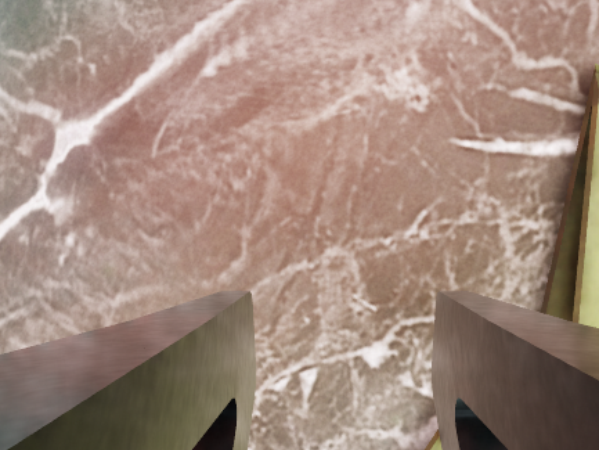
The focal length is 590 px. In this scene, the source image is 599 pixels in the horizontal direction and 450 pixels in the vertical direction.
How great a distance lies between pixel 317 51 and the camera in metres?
0.196

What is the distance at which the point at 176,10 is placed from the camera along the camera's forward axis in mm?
214

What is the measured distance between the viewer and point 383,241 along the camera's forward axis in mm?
182

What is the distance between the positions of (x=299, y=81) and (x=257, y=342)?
8.7cm

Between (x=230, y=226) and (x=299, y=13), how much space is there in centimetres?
7.6

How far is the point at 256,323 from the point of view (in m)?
0.191

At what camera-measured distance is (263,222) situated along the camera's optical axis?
0.637ft

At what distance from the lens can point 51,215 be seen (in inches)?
8.62

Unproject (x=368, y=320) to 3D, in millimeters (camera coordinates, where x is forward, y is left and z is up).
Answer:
(180, -21, -29)

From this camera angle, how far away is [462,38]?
182 millimetres

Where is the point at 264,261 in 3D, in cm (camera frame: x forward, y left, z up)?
(19.2, 1.1, -1.1)

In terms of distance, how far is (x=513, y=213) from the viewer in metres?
0.171

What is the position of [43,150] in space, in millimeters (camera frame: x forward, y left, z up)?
(224, 94, 28)

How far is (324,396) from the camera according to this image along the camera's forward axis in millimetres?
181

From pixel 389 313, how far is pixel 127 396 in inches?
5.74

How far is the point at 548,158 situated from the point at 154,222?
0.130 m

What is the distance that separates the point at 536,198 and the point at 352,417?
0.085m
